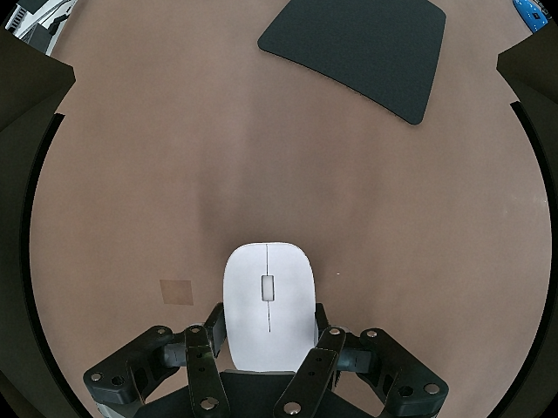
1. Work out how far pixel (132, 118) is from the camera's viewpoint. I need it in mm.
174
2. Find out if pixel (213, 116) is farther than 120mm from the camera
(Y/N)
Y
3. How far from pixel (139, 293) is pixel (348, 386)? I need it in mm.
225
4. Find the distance between pixel (239, 225) and pixel (213, 116). I need it in mm.
92
